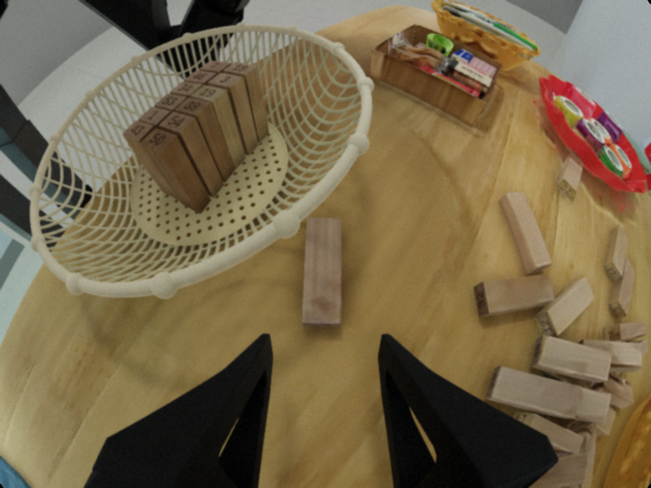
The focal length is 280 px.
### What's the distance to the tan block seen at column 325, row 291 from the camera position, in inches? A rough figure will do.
About 6 inches

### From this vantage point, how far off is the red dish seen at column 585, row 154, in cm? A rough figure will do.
About 21 centimeters

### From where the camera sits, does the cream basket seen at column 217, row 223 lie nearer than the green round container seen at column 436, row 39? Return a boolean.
True

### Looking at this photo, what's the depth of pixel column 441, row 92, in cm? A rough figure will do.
About 23 centimeters

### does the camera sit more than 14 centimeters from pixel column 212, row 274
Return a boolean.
False

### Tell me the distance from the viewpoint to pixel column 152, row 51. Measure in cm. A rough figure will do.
About 18 centimeters

